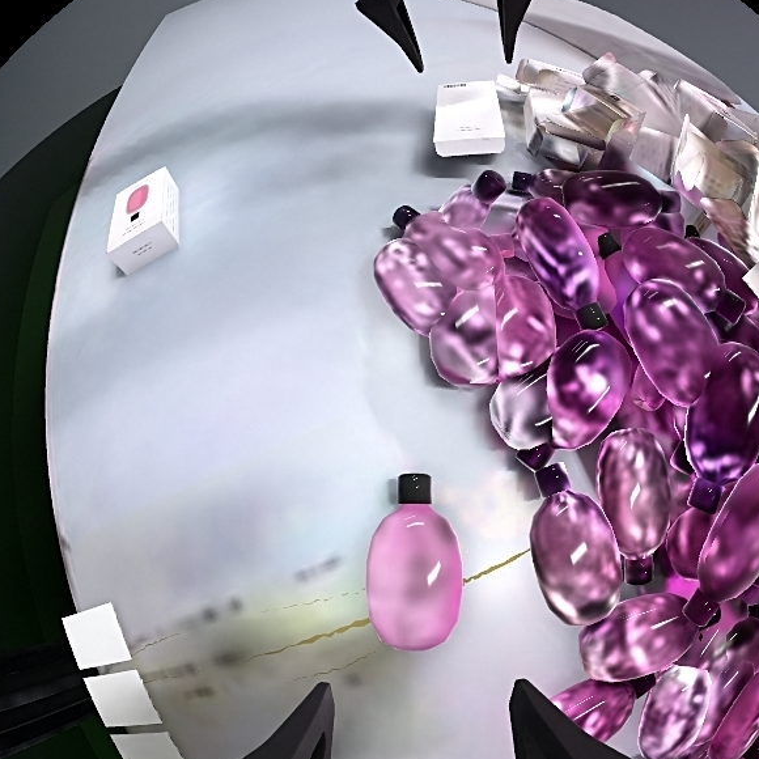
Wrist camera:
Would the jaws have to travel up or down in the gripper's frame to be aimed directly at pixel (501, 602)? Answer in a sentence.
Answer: To aim directly at pixel (501, 602), the end effector must shift, in its own frame, down.
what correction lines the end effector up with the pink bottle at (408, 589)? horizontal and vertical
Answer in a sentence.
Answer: Shift 4mm left and 6mm up.
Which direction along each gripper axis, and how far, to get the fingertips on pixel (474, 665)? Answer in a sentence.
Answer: Move the gripper 26mm right, 41mm down and 48mm forward.
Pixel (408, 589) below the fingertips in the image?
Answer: No.
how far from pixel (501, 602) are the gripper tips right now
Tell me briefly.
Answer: approx 74mm
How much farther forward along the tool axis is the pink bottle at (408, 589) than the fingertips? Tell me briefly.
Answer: About 48mm.
